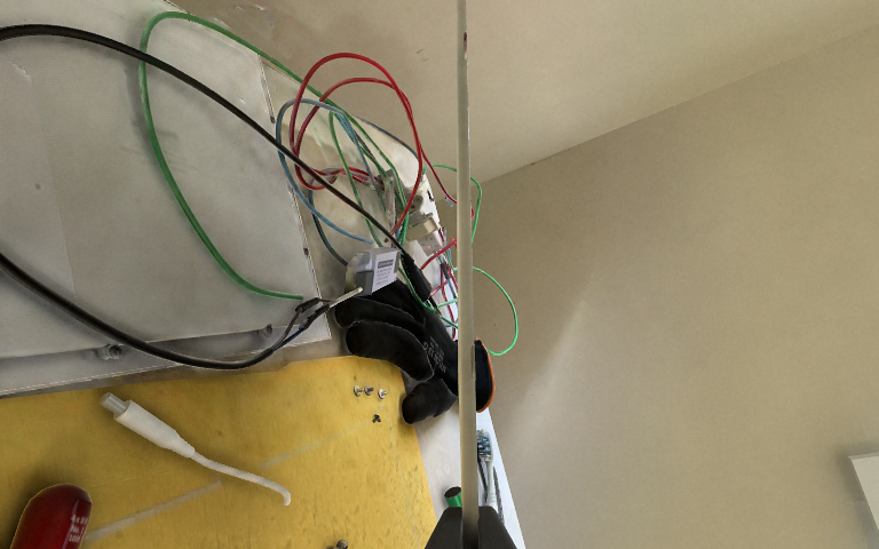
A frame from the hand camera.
Question: Must the jaws be moved left so they line up with the black cable at 7,32? Return a boolean.
Answer: True

Question: Tell me whether the jaws would still fall short of the black cable at 7,32 once pushed 0.25 meters along their axis. Return a boolean.
Answer: False

Question: In the gripper's frame, what's the up/down move from the current aim to the black cable at 7,32 in m?
Answer: 0.107 meters up

